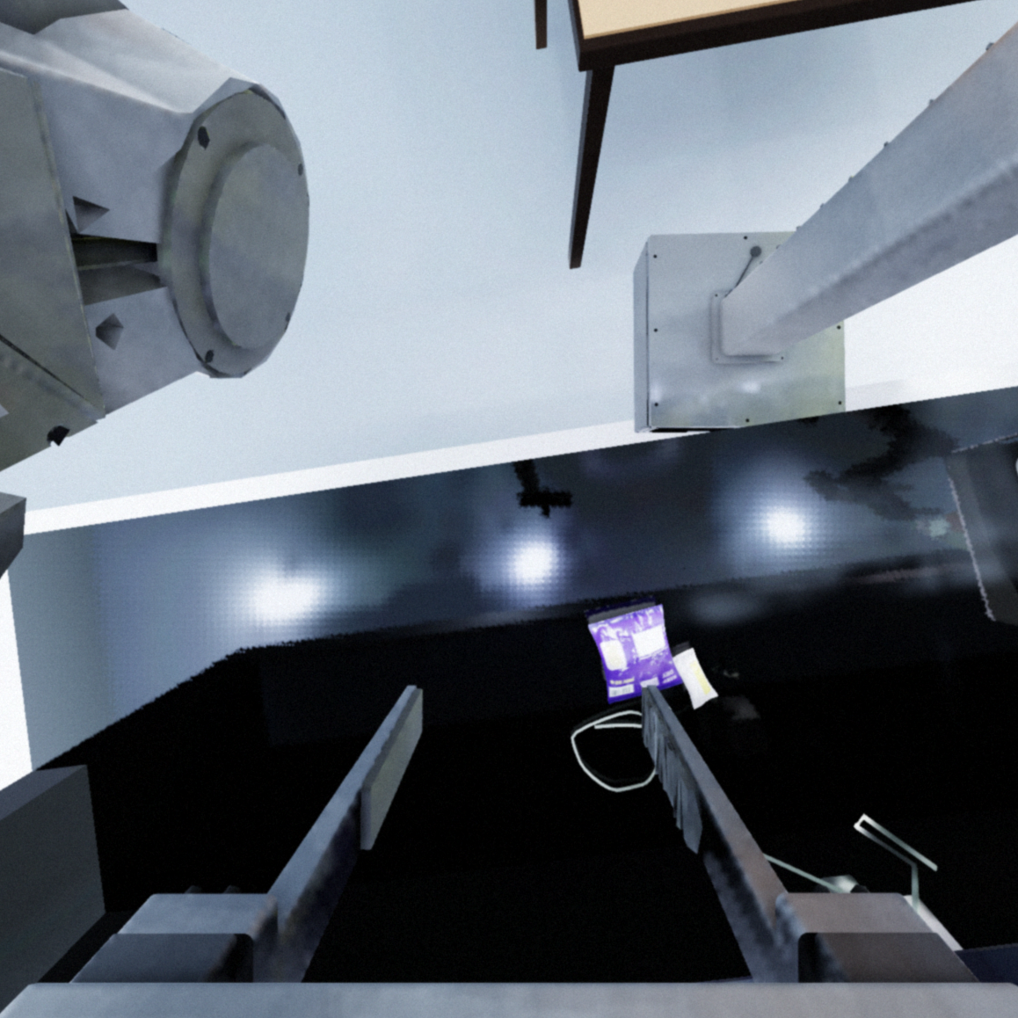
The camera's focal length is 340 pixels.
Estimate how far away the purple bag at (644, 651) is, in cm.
54.5
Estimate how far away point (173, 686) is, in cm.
59.2
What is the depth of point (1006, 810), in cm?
54.6
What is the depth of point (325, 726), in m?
0.583
